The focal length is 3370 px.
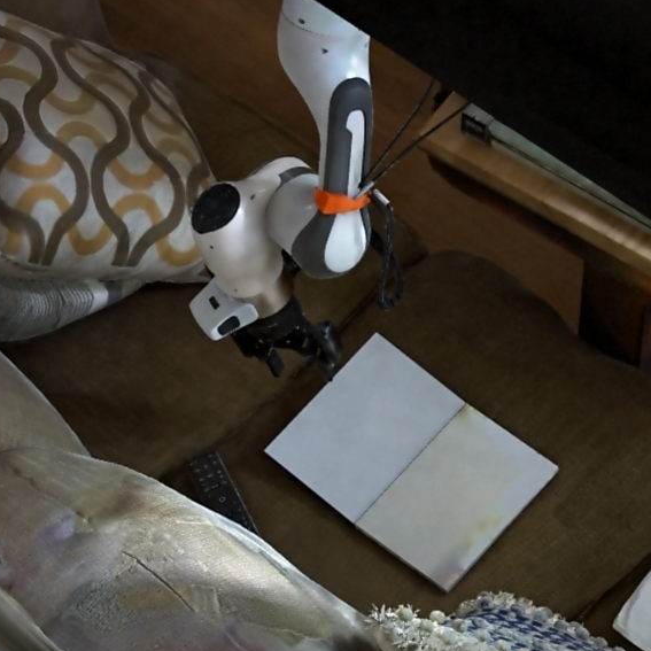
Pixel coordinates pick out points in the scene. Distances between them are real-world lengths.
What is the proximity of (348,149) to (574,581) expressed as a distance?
675mm

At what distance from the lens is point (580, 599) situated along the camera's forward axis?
4308 millimetres

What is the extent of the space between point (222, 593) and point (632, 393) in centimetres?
80.3

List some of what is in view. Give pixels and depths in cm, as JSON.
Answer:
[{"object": "cushion", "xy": [38, 518], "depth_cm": 391.5}, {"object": "booklet", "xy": [432, 465], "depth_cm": 438.3}]

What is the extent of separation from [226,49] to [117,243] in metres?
1.094

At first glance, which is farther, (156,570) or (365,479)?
(365,479)

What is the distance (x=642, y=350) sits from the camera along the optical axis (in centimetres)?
447.8

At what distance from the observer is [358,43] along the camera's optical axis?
158.06 inches

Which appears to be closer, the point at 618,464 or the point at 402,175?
the point at 618,464

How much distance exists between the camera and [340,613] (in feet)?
13.187

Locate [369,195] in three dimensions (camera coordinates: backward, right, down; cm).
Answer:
(-407.5, 5.3, -15.7)

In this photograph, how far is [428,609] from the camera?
429.1 cm

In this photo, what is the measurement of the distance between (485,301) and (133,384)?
0.486 m

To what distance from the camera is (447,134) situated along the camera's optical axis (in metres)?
4.400

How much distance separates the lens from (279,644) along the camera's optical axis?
3.828 meters

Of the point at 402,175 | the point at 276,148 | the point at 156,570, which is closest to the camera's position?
the point at 156,570

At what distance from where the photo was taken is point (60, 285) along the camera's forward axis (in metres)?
4.477

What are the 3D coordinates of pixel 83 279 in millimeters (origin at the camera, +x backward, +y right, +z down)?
(-4411, -317, -60)
